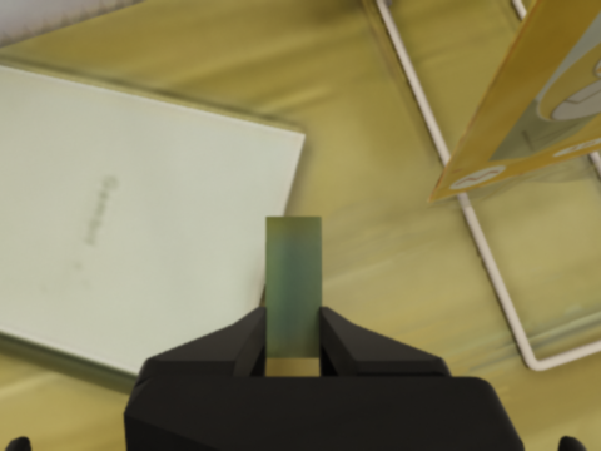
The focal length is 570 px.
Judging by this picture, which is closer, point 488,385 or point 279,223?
point 488,385

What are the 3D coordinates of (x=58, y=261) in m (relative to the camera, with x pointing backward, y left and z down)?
(-0.279, 0.120, 0.018)

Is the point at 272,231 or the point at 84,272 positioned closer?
the point at 272,231

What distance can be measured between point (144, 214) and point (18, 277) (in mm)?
70

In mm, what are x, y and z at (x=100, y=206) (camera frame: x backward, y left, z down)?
(-283, 100, -10)

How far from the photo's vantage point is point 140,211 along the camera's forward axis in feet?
0.922

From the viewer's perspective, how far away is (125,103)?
0.293 meters

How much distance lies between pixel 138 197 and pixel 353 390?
0.665 ft

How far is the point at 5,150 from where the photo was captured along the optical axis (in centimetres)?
29.3

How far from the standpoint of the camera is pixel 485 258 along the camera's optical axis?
26.6 centimetres

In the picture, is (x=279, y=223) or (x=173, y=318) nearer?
(x=279, y=223)

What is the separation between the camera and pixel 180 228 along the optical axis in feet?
0.912

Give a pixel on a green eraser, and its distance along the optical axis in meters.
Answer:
[298,291], 0.189 meters

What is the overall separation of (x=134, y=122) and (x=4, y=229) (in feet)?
0.279

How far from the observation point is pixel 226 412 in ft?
0.339

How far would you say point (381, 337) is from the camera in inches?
5.40

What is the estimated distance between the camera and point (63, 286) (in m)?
0.276

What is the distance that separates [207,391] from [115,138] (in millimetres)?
213
